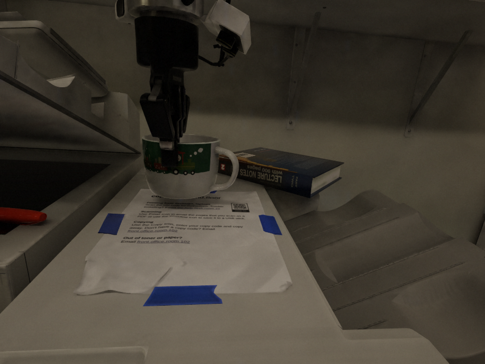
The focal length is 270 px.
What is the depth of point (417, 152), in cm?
93.5
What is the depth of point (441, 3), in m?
0.541
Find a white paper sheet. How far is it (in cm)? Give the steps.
Position in the image: (182, 241)
Opposite edges: (94, 246), (279, 250)
Span in pixels = √((279 − 94)² + (250 − 246)²) = 185 px
Real span ≈ 21.7 cm
Depth = focal length × real span / span in pixels = 270 × 21.7 / 185 = 31.7 cm
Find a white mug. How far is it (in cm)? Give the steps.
Position in the image: (205, 150)
Opposite edges: (144, 167), (238, 164)
Span in pixels = √((238 − 144)² + (167 − 164)²) = 94 px
Real span ≈ 14.0 cm
Depth = focal length × real span / span in pixels = 270 × 14.0 / 94 = 40.2 cm
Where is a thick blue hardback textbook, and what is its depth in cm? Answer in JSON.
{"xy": [287, 167], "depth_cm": 56.1}
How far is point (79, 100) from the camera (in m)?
0.374
